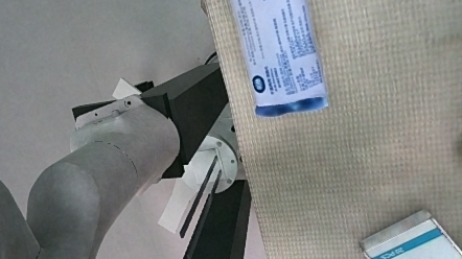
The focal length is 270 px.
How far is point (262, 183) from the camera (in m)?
0.53
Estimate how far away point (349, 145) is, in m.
0.48
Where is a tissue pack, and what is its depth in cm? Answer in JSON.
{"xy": [294, 50], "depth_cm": 35.8}
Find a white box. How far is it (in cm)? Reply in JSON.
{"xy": [392, 253], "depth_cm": 48.1}
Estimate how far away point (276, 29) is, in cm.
36.2
